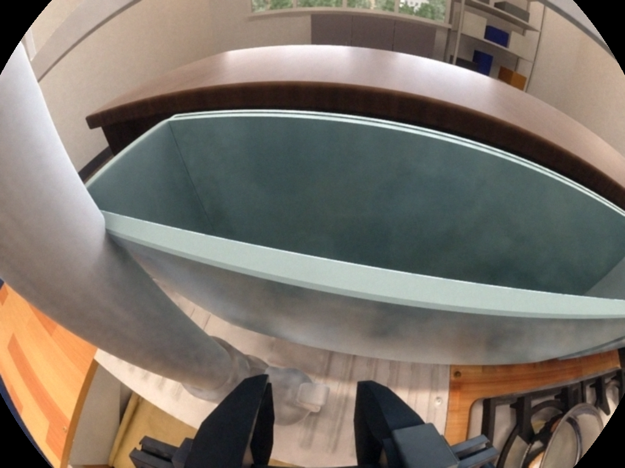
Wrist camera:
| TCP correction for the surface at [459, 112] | right: 4.6 inches, up: 6.4 inches |
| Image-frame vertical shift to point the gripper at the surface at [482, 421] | down |
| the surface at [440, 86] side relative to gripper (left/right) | right |
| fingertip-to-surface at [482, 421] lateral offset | right: 5.1 inches |
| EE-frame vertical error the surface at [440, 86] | up: 8.6 inches |
